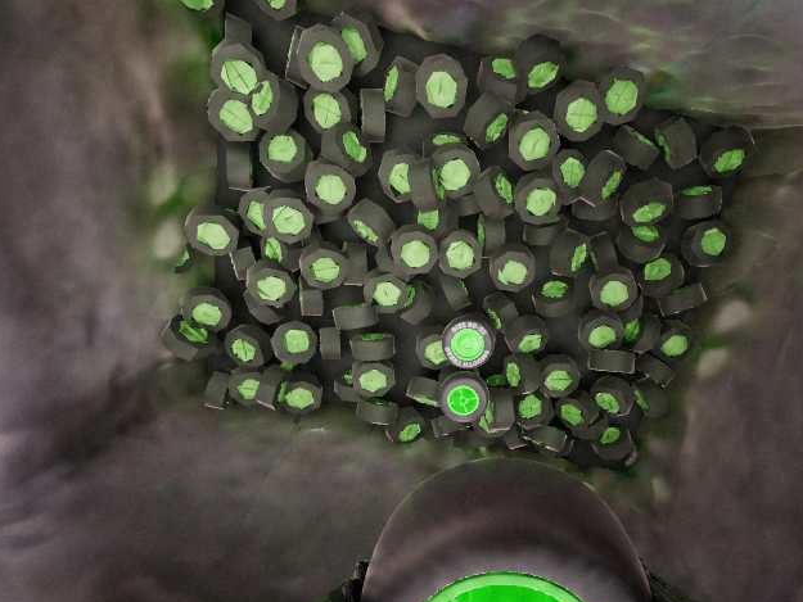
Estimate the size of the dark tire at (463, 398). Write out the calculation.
Real size ≈ 5.2 cm
Edges: (463, 371), (463, 422)
Size in pixels = 422 - 371 = 51 px
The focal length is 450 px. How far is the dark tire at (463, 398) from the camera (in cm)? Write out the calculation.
Depth = focal length * real size / size in pixels = 450 * 5.2 / 51 = 45.9 cm
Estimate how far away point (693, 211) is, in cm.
45.7
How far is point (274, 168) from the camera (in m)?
0.43
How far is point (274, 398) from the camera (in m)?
0.48
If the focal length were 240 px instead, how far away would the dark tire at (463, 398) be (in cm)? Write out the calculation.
Depth = focal length * real size / size in pixels = 240 * 5.2 / 51 = 24.5 cm
